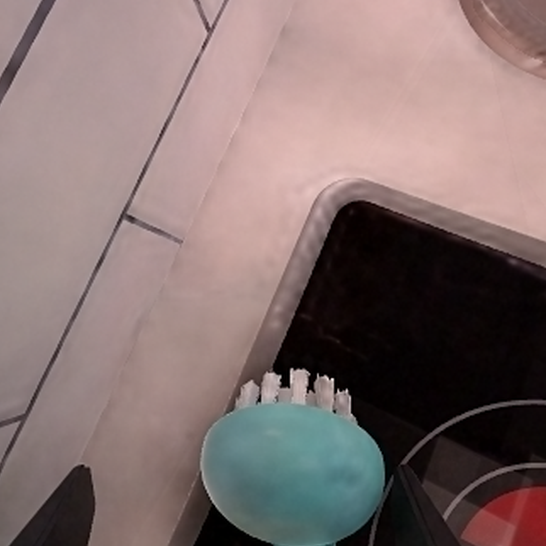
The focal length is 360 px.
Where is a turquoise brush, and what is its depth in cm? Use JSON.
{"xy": [284, 477], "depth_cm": 6.6}
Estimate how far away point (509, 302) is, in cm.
9.8
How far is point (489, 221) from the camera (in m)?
0.107
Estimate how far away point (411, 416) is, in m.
0.097
